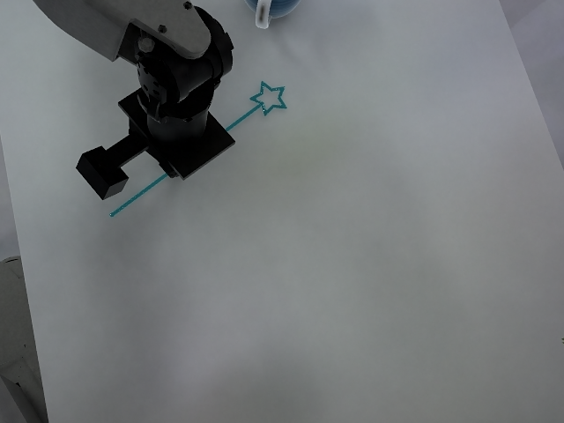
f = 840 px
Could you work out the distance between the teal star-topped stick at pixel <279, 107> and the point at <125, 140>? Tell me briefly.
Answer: Roughly 0.219m.
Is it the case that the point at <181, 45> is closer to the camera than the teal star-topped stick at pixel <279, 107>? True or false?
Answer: True
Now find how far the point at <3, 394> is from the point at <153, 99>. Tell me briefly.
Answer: Somewhere around 0.442m.
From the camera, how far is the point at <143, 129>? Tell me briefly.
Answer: Approximately 0.812m.
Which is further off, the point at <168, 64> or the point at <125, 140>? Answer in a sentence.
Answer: The point at <125, 140> is farther.
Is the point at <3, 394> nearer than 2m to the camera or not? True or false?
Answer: True
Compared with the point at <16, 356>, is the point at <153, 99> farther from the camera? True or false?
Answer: False
